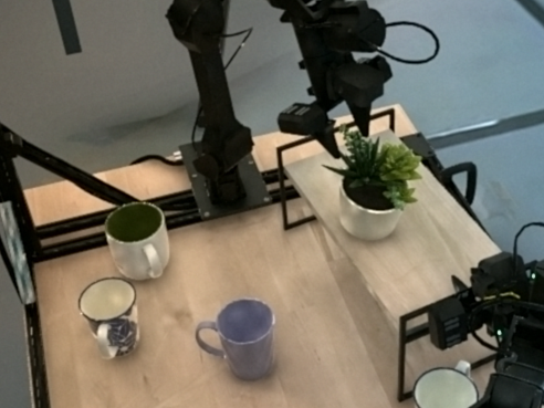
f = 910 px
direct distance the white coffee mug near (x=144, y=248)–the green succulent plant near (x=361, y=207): 38 centimeters
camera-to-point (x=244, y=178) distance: 166 centimeters
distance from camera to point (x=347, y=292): 148 centimeters
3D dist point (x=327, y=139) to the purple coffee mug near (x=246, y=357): 33 centimeters
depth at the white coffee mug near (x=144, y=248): 146 centimeters
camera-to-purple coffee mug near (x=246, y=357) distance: 132 centimeters
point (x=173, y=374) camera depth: 139 centimeters
